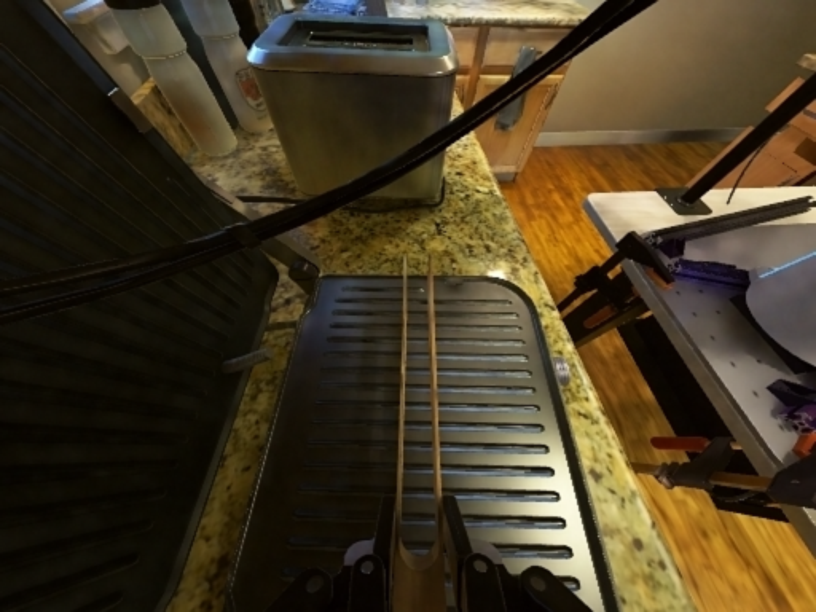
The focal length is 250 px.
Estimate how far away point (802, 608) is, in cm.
84.0
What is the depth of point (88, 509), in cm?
11.5
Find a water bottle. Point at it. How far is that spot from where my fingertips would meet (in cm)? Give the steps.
Where the fingertips would meet: at (418, 513), depth ≈ 13.3 cm
Water bottle: at (206, 123), depth ≈ 46.2 cm
Forward = object depth - fingertip depth = 46.2 - 13.3 = 32.9 cm
Right of the fingertips ≈ -38.3 cm
Down from the fingertips ≈ -45.3 cm
Total distance = √(forward² + right² + down²) = √(32.9² + (-38.3)² + (-45.3)²) = 67.8 cm
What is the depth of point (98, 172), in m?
0.12
